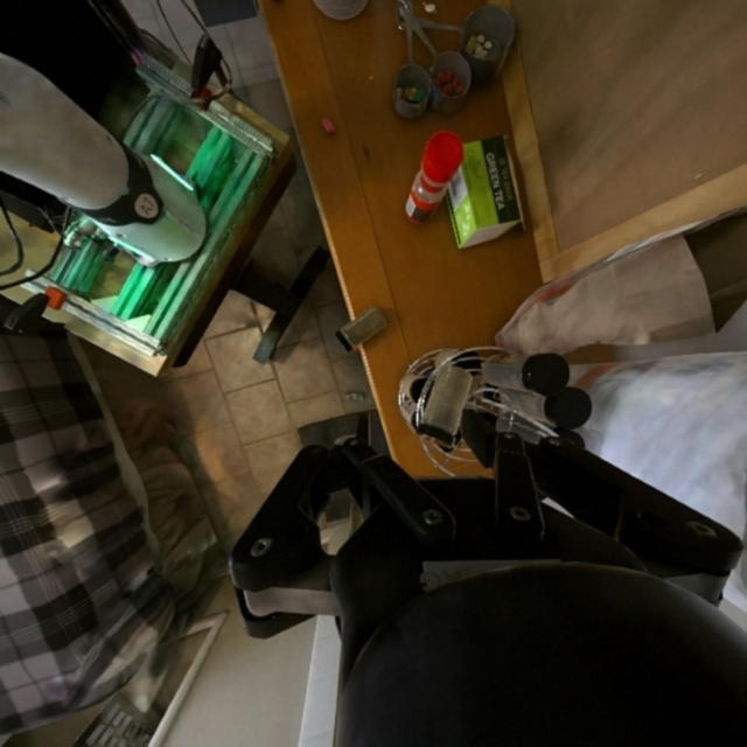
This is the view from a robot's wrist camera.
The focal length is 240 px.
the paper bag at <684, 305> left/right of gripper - right
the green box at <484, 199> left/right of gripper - right
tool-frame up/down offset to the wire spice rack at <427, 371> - 0.035 m down
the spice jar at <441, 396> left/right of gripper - right
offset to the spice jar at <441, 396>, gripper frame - 0.051 m right / 0.019 m down / 0.104 m forward
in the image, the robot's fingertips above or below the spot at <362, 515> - above
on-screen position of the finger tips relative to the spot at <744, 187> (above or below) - below
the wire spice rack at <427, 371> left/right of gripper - right
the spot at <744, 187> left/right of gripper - right
